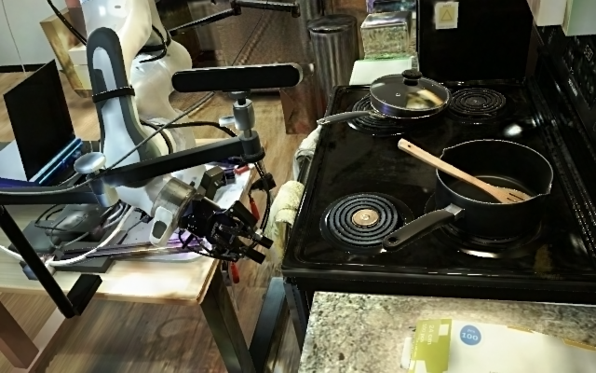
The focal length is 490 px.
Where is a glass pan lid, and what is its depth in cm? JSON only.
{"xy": [386, 97], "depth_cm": 122.8}
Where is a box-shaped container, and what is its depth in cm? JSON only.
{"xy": [386, 24], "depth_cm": 173.9}
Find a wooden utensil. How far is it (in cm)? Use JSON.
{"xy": [436, 162], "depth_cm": 93.9}
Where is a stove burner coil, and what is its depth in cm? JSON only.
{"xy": [367, 214], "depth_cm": 100.8}
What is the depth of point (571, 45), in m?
1.029
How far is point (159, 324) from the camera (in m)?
2.031
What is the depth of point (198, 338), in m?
1.950
